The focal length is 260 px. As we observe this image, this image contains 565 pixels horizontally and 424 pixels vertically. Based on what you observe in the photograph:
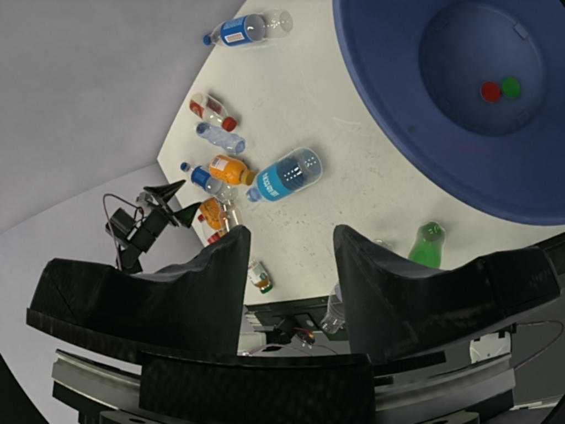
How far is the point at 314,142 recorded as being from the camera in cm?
49.0

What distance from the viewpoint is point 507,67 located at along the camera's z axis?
0.217 m

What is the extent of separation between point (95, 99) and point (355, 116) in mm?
574

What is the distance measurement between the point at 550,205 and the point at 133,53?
666 millimetres

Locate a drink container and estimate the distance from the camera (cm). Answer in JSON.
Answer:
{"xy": [215, 108], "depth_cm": 56.0}

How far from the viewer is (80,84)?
37.1 centimetres

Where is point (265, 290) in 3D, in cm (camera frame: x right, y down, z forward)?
(-5.2, 23.6, 74.0)

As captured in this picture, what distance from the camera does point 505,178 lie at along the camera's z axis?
0.145m

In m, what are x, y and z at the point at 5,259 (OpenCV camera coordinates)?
(-0.943, 0.161, 0.485)

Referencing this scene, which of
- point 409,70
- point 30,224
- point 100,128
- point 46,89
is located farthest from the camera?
point 30,224

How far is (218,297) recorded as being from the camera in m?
0.089

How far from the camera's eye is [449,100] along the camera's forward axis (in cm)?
29.9

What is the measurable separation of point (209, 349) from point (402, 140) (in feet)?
0.492

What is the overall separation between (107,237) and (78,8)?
762mm

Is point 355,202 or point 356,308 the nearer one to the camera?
point 356,308

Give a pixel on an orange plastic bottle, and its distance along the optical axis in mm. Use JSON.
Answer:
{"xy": [219, 165], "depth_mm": 609}

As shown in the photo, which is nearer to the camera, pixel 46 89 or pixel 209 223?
pixel 46 89

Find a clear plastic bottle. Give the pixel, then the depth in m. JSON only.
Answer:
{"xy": [284, 184], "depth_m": 0.485}

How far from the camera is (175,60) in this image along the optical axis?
0.515 metres

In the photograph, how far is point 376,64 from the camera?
0.524 feet
